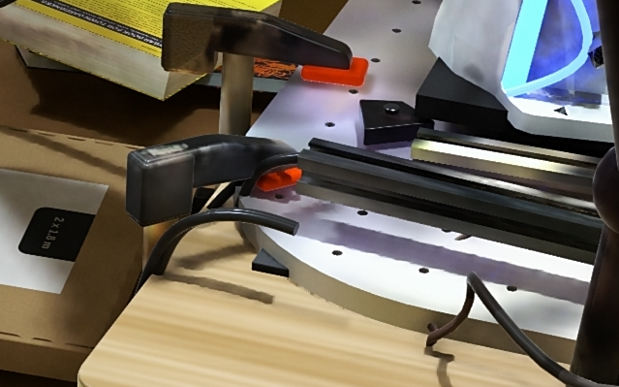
Report the depth value at point (5, 368). No need to be exact. About 5 feet.
I'd like the distance from the camera to point (121, 199). No need to be exact. About 6 feet.
Find the real distance, not the image one, between point (290, 161) and point (612, 17). No need to be exact. About 1 foot.
Now determine: point (612, 17) or point (290, 161), which is farther from the camera? Point (290, 161).
What's the distance from my viewpoint to point (257, 36)? No need to be exact. About 4 feet.
Give me the depth of point (207, 258). No need to be exact. About 4 feet.
Is point (541, 82) less than 1.9 feet away from where the picture was taken? Return a boolean. False
